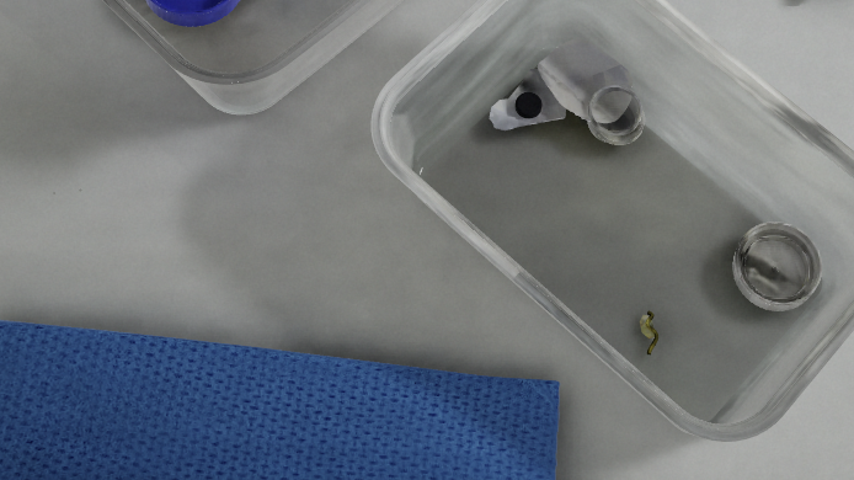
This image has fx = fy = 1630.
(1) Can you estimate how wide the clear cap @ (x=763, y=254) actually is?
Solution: 3.2 centimeters
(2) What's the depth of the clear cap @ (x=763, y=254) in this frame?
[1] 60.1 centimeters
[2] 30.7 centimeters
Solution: 1
